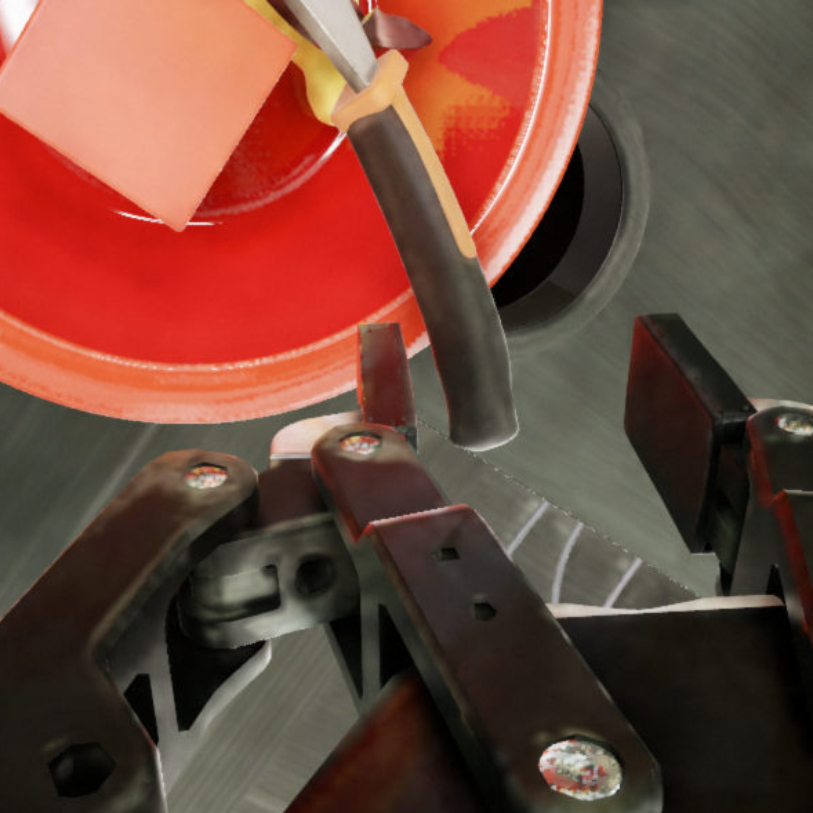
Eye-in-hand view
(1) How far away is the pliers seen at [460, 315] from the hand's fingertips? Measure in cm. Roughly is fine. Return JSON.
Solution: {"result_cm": 6}
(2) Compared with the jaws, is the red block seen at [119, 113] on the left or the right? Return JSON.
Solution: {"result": "left"}
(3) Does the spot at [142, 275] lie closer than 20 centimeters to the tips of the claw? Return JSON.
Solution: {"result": true}
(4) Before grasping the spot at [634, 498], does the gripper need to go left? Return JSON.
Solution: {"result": false}
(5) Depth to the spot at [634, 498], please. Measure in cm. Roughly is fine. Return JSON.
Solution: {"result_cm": 34}
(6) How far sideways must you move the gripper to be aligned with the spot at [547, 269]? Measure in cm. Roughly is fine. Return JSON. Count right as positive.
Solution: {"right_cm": 6}
